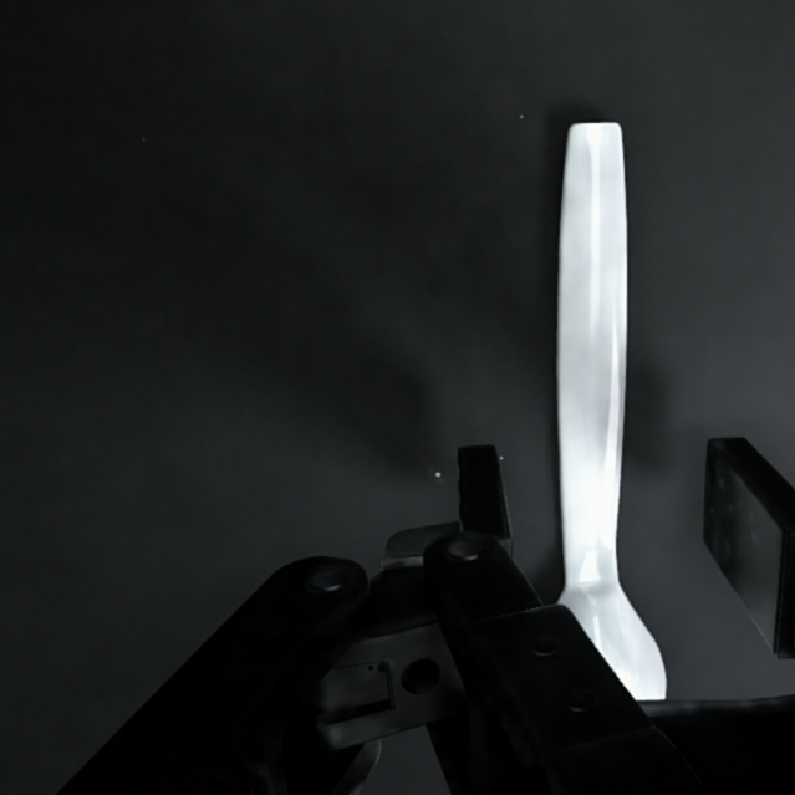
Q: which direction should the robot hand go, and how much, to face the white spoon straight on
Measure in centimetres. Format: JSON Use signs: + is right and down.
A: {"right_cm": 0.1, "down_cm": -1.8}
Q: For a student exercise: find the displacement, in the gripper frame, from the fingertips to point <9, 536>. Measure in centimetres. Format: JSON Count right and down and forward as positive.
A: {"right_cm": -11.4, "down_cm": 1.3, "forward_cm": 0.8}
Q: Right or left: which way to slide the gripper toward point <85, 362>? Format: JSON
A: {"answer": "left"}
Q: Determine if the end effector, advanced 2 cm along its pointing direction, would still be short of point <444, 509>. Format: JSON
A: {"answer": false}
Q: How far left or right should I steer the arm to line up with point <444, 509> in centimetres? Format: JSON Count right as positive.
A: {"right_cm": -2.8}
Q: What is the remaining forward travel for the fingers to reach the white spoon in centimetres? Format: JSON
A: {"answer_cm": 0.6}
